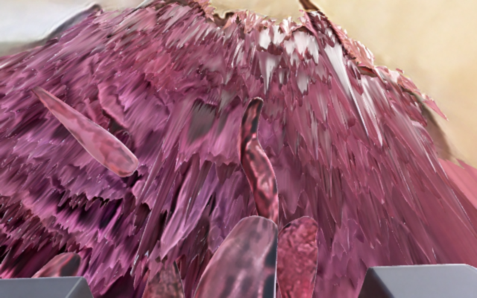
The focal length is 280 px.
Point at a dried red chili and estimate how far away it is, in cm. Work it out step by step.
Location: (77, 122)
Edges: (76, 139), (90, 120)
Span in pixels = √((90 - 76)² + (139 - 120)²) = 24 px
Real span ≈ 1.7 cm
Distance = focal length · real span / span in pixels = 280 · 1.7 / 24 = 19.8 cm
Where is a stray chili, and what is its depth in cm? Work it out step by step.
Location: (259, 162)
Edges: (243, 169), (271, 164)
Span in pixels = √((271 - 243)² + (169 - 164)²) = 28 px
Real span ≈ 2.5 cm
Distance = focal length · real span / span in pixels = 280 · 2.5 / 28 = 25.0 cm
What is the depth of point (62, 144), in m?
0.22
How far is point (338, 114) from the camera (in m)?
0.27
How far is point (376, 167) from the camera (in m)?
0.26
